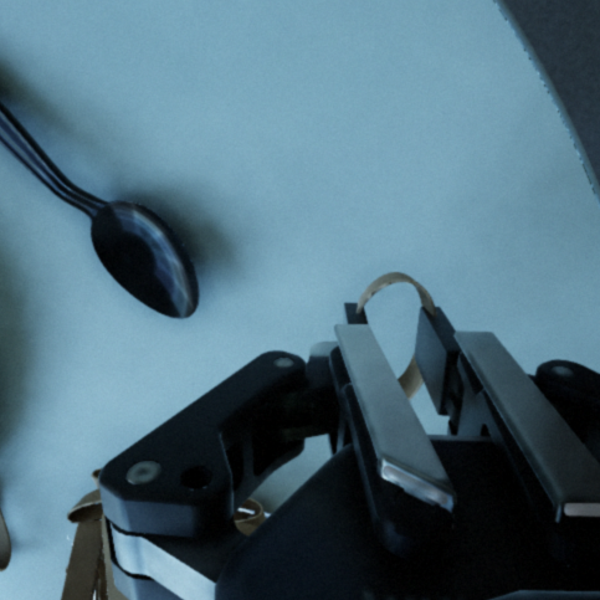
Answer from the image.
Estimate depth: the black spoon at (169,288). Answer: Around 20 centimeters
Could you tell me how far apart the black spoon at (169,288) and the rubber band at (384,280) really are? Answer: Around 10 centimeters
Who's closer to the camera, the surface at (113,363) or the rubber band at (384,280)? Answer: The rubber band at (384,280)
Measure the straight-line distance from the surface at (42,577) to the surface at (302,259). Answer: Around 26 centimeters
